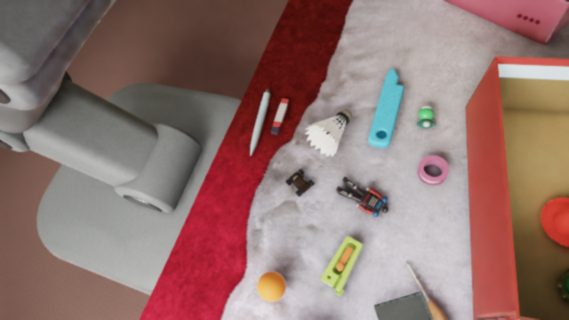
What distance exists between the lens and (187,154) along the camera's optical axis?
878 mm

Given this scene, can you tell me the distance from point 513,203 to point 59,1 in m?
0.603

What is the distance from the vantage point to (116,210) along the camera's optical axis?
916 mm

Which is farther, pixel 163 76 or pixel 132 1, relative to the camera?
pixel 132 1

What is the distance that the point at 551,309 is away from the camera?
0.421m

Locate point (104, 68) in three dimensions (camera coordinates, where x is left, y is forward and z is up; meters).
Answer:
(0.798, 1.571, 0.404)

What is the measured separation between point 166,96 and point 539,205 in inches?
37.11

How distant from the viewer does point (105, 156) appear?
78.5 centimetres

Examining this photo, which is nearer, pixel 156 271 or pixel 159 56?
pixel 156 271

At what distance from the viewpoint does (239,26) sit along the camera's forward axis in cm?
151.2

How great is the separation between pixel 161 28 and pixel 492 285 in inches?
64.27

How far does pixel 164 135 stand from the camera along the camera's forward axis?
0.858 m

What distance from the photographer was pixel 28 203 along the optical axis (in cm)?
133.0

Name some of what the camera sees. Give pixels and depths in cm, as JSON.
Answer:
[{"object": "orange ball", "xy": [276, 286], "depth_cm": 47.3}, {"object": "pink spool", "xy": [424, 163], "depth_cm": 52.6}, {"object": "small rectangular bar", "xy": [279, 113], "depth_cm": 62.9}, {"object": "lime green toy", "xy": [332, 276], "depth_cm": 48.3}, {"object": "white shuttlecock", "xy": [319, 137], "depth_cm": 59.2}, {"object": "white pen", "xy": [260, 125], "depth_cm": 62.4}]

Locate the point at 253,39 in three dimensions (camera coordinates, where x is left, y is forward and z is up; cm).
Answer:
(12.6, 146.0, 49.7)

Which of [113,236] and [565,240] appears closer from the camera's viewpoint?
[565,240]

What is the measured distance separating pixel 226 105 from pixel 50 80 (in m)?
0.597

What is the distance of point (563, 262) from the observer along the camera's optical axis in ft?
1.443
